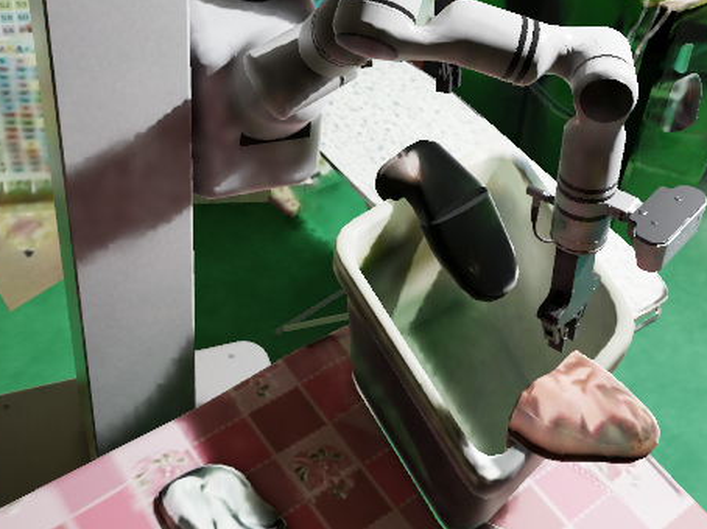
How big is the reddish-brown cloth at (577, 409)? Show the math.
Actual size: about 15.4 cm
Opposite edges: (518, 396), (658, 427)
Apparent size = sqrt((658 - 518)^2 + (427 - 396)^2) = 143 px
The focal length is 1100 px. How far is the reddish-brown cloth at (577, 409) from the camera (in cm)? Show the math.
Distance = focal length * actual size / apparent size = 1100 * 15.4 / 143 = 118.5 cm
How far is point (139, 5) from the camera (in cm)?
119.9
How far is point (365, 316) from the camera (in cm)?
130.8
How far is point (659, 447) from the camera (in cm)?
240.2
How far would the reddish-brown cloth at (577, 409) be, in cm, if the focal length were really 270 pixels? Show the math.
Distance = focal length * actual size / apparent size = 270 * 15.4 / 143 = 29.1 cm
